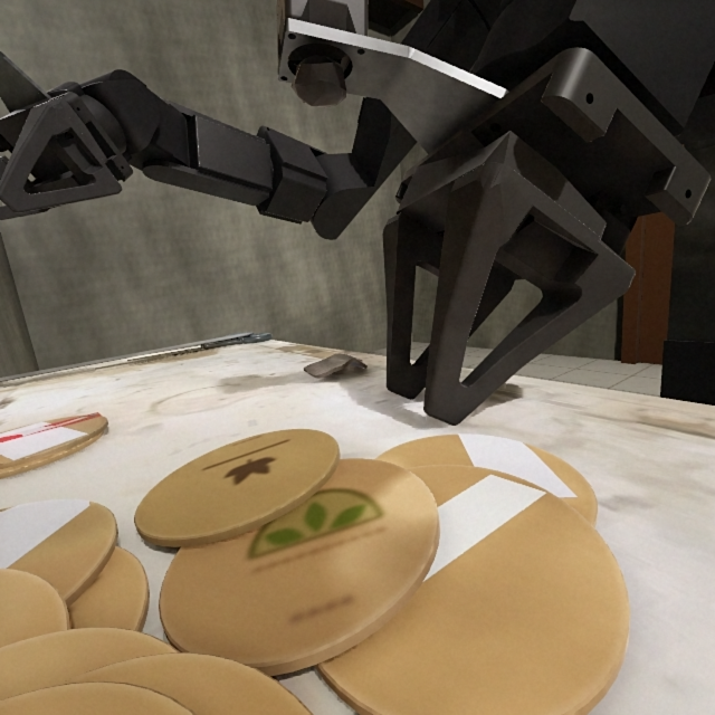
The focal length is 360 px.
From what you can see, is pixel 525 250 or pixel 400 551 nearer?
pixel 400 551

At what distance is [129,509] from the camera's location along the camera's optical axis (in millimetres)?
98

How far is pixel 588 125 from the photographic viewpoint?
92 mm

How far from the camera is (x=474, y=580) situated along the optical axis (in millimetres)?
58

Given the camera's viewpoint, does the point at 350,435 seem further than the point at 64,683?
Yes

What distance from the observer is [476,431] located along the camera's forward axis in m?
0.12

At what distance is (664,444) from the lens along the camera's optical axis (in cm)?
10.4

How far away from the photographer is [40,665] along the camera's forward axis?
0.05 metres

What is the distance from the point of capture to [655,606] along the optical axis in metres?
0.06

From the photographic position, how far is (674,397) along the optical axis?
434mm

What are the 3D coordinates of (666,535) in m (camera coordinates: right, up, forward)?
(0.060, -0.035, 0.070)

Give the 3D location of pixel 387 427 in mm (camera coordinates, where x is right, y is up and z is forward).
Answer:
(11, -27, 137)

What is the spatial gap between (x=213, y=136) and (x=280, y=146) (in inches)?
3.75

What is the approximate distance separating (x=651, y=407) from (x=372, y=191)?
52.4 centimetres

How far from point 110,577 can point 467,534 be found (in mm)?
70

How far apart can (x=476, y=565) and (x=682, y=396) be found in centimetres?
51.9

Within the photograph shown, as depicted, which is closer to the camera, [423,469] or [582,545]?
[582,545]
